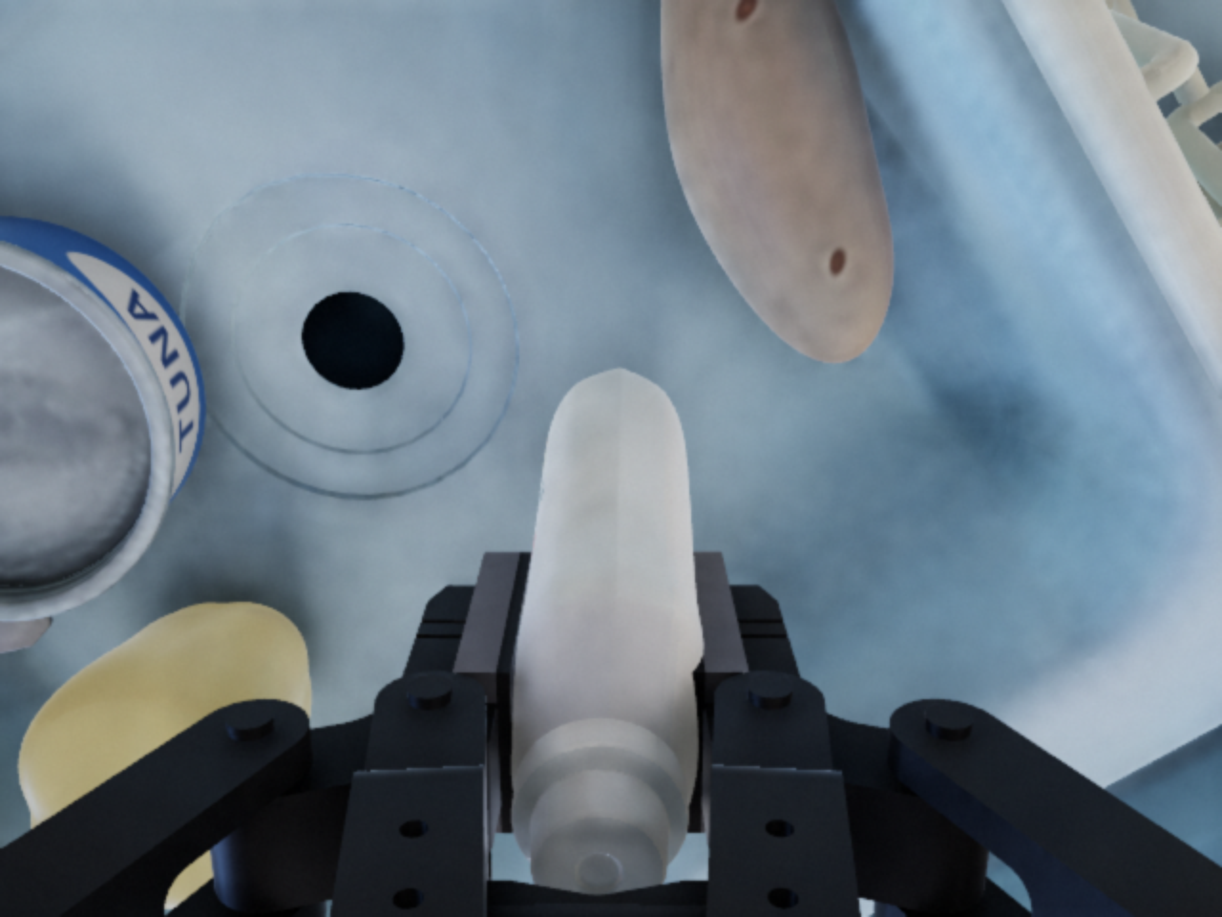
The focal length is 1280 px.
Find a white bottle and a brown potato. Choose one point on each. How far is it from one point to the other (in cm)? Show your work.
White bottle: pixel (587, 658), depth: about 14.2 cm
Brown potato: pixel (802, 106), depth: about 17.8 cm
Difference across the image: about 7.7 cm
Depth difference = 17.8 - 14.2 = 3.6 cm
Distance = sqrt(difference across the image^2 + depth difference^2) = sqrt(7.7^2 + 3.6^2) = 8.5 cm
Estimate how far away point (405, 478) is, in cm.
23.7
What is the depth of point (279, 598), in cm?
24.4
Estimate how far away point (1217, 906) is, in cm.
10.8
